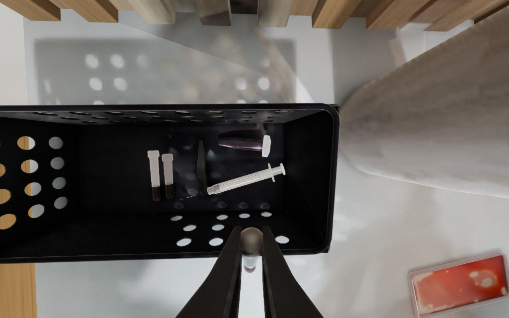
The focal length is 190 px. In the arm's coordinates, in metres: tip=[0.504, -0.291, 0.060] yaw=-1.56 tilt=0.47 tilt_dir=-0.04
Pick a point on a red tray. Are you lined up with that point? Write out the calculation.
Red tray: pixel (485, 285)
Going straight down, the gripper lands at: (250, 185)
Error right in the picture ~ 0.299 m
Error up in the picture ~ -0.130 m
Picture right, in the arm's axes = (cos(yaw), sin(yaw)) = (cos(-1.56), sin(-1.56)) = (0.011, -1.000)
Picture up, in the arm's axes = (-sin(yaw), cos(yaw)) = (1.000, 0.011)
Move = error right * picture right + error up * picture up = 0.299 * (0.011, -1.000) + (-0.130) * (1.000, 0.011) = (-0.127, -0.300) m
Goal = tip + move = (0.504, -0.291) + (-0.127, -0.300) = (0.377, -0.591) m
Distance to move = sqrt((-0.127)**2 + (-0.300)**2) = 0.326 m
Lined up (within 0.02 m)? 0.326 >= 0.02, so no
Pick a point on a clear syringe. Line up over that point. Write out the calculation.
Clear syringe: pixel (201, 170)
Going straight down, the gripper lands at: (250, 185)
Error right in the picture ~ -0.055 m
Error up in the picture ~ 0.020 m
Picture right, in the arm's axes = (cos(yaw), sin(yaw)) = (cos(-1.56), sin(-1.56)) = (0.011, -1.000)
Picture up, in the arm's axes = (-sin(yaw), cos(yaw)) = (1.000, 0.011)
Move = error right * picture right + error up * picture up = -0.055 * (0.011, -1.000) + 0.020 * (1.000, 0.011) = (0.019, 0.055) m
Goal = tip + move = (0.504, -0.291) + (0.019, 0.055) = (0.523, -0.236) m
Distance to move = sqrt(0.019**2 + 0.055**2) = 0.058 m
Lined up before moving (within 0.02 m)? 0.058 >= 0.02, so no
